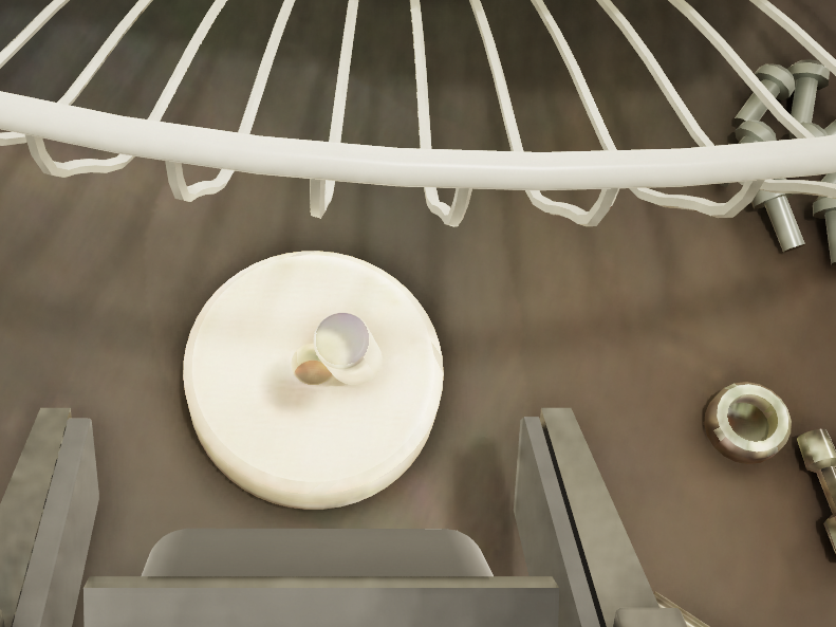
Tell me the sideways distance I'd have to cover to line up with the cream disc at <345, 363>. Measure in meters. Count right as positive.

+0.006

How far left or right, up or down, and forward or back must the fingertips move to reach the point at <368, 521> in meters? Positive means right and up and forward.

[+0.010, -0.024, +0.015]

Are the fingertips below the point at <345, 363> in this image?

yes

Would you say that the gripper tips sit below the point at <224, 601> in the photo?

no

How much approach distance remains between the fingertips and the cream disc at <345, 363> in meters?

0.012

